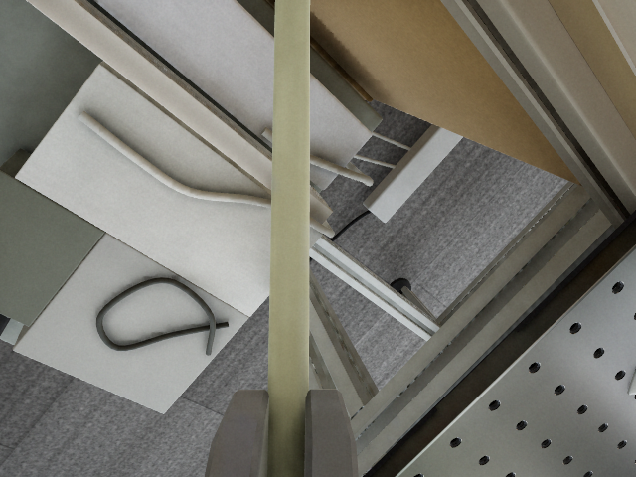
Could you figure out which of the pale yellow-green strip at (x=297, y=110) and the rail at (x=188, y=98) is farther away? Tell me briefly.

The farther one is the rail.

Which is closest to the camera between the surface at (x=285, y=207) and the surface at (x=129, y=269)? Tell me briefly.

The surface at (x=285, y=207), by the look of it.

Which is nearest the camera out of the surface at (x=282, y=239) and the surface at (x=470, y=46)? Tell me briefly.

The surface at (x=282, y=239), it seems.

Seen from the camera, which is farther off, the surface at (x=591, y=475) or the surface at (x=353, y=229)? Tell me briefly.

The surface at (x=353, y=229) is further.

